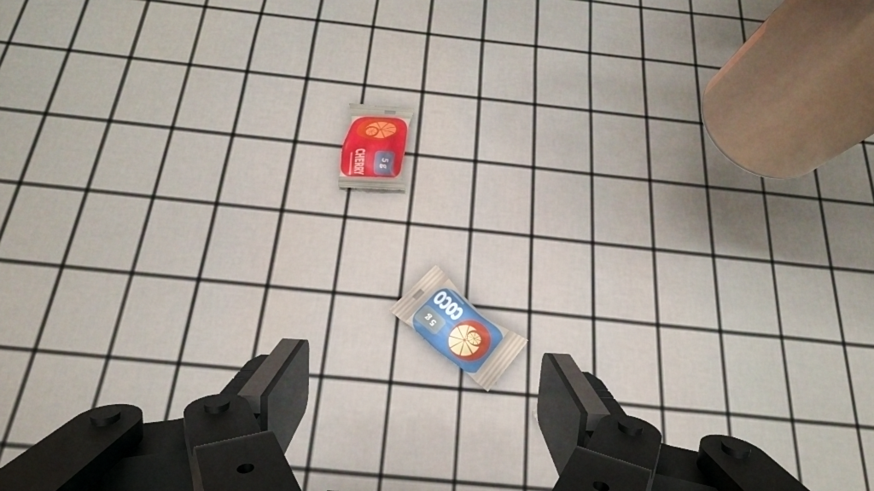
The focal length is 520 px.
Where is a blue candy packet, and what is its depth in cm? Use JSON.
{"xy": [424, 307], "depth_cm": 29.5}
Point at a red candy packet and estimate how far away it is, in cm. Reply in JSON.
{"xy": [381, 143], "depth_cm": 32.3}
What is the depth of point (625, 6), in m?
0.381
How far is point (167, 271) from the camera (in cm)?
29.7
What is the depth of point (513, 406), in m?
0.287
